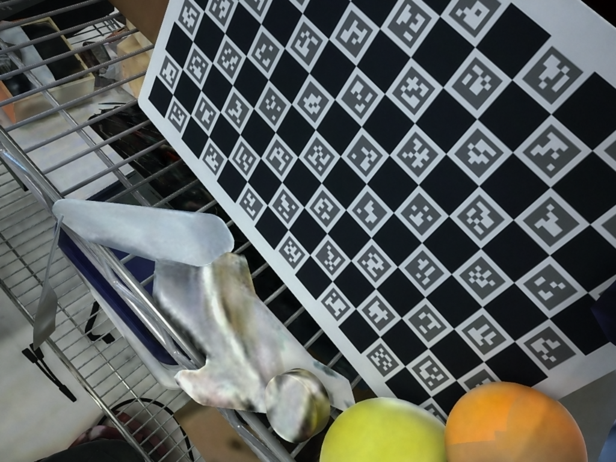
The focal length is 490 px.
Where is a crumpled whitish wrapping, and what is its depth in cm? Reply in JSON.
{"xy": [230, 306], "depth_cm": 30.6}
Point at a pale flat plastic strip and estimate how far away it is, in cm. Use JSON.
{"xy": [138, 225], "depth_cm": 31.8}
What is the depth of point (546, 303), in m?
0.209
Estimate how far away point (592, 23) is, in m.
0.172
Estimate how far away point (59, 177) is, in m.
0.763
